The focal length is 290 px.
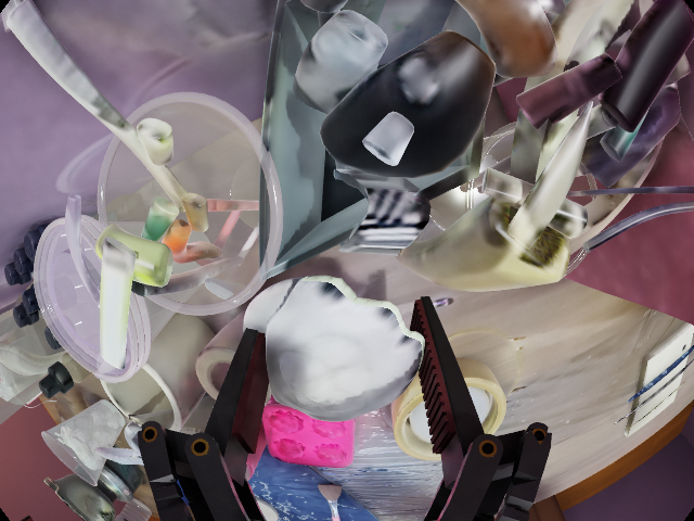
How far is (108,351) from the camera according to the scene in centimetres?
5.7

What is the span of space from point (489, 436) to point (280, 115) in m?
0.12

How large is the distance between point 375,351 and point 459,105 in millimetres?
88

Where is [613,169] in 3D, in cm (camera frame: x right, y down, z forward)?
(8.6, -2.9, 6.4)

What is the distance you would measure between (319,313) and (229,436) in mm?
54

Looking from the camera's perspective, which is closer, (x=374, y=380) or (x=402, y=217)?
(x=402, y=217)

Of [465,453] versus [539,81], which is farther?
[465,453]

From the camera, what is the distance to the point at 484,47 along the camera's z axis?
0.06 meters

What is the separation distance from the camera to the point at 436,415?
9.6 cm

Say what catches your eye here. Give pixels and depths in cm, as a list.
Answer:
- white scalloped cup (371, 357): 10.8 cm
- dark purple handle (627, 92): 3.3 cm

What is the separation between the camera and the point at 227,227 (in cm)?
16.7

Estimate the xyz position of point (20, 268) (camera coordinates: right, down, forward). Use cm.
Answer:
(-25.2, 0.6, 12.4)

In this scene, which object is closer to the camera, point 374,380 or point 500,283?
point 500,283

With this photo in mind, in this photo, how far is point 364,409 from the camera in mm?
122

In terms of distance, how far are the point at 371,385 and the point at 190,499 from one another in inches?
3.46

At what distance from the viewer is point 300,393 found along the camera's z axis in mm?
112

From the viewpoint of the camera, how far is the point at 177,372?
16.1 cm

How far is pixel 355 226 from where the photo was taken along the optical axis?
0.08 metres
